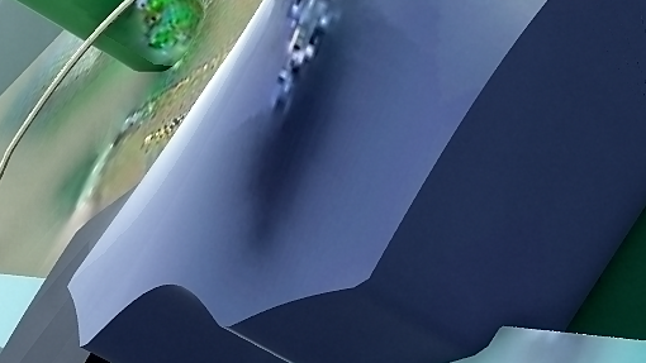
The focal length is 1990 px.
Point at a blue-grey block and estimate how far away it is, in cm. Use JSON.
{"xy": [424, 72], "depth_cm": 75.2}
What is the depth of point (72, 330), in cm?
103.6
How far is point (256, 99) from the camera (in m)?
0.808
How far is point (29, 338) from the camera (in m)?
1.084
